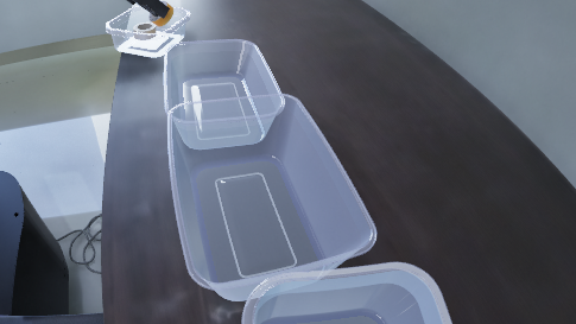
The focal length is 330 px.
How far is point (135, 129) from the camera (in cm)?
34.8
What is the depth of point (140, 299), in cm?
20.4
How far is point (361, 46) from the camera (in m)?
0.597
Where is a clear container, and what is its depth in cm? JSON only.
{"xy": [242, 239], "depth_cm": 25.8}
